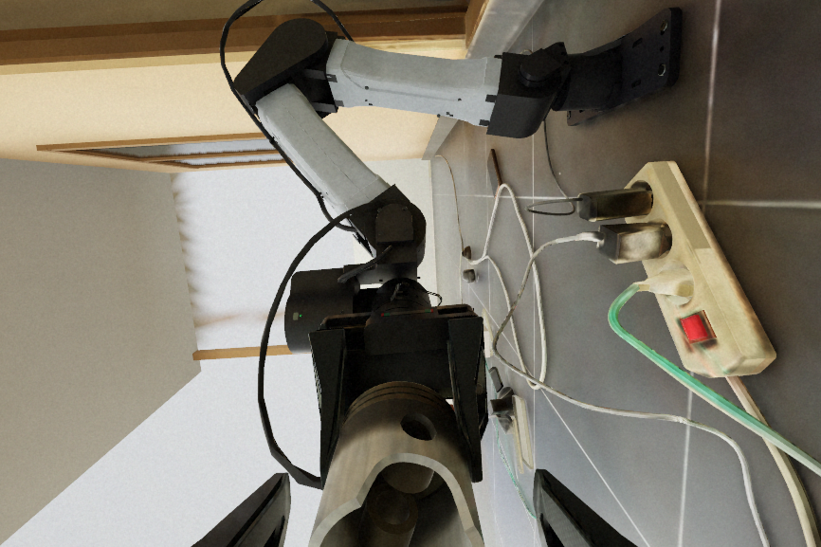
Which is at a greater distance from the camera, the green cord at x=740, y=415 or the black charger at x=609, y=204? The black charger lies farther out.
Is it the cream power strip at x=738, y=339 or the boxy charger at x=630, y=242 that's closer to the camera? The cream power strip, by the look of it.
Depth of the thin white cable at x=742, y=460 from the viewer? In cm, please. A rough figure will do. 25 centimeters.
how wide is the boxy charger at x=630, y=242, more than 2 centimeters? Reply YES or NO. YES
